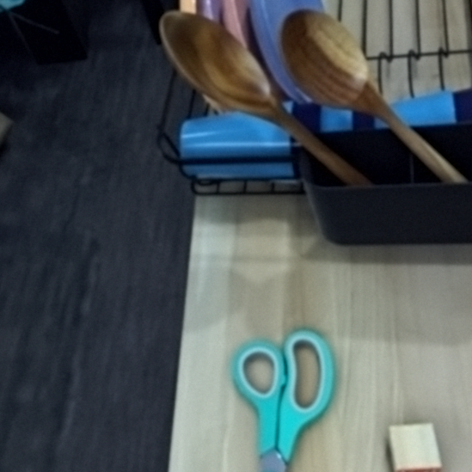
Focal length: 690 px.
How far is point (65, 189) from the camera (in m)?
1.906
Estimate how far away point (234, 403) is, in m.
0.553
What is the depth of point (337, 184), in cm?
57.6
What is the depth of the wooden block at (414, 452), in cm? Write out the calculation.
Physical size ≈ 3.0 cm
Edges: (392, 454), (437, 451)
Size in pixels = √((437 − 392)² + (454 − 451)²) = 45 px
Distance from the camera = focal length × physical size ÷ size in pixels = 690 × 3.0 ÷ 45 = 46.0 cm
